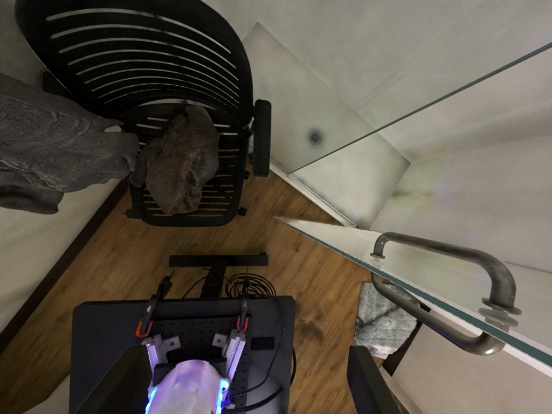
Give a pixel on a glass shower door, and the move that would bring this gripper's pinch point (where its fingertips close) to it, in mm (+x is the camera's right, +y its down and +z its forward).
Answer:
(513, 303), offset (284, 47, 121)

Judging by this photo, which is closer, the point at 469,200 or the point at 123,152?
the point at 123,152

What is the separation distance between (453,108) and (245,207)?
1.301 metres

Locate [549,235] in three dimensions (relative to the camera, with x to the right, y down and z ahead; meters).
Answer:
(0.979, 0.103, 0.673)

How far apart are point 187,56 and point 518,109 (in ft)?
4.467

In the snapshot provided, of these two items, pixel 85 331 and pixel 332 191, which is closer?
pixel 85 331

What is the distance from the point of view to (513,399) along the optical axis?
98.2cm

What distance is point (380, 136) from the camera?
4.808ft

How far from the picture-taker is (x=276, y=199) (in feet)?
4.353

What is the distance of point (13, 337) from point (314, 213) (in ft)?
6.297

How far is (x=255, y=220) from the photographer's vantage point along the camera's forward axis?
51.32 inches

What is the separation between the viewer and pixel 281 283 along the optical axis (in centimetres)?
136.0

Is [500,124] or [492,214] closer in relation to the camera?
[492,214]

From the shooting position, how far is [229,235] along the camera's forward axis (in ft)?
4.174

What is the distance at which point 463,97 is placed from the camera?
92.6 centimetres

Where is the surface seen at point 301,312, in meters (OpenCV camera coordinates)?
(0.187, 0.790, 1.400)

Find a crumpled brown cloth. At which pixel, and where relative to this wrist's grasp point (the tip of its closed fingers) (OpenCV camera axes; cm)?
(166, 187), offset (-38.0, -13.5, 57.8)

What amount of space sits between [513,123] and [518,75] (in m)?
0.251

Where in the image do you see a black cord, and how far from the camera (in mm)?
[242,410], 498 mm

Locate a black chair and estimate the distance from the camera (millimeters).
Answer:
(218, 28), 386 millimeters

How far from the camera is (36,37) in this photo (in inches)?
14.30
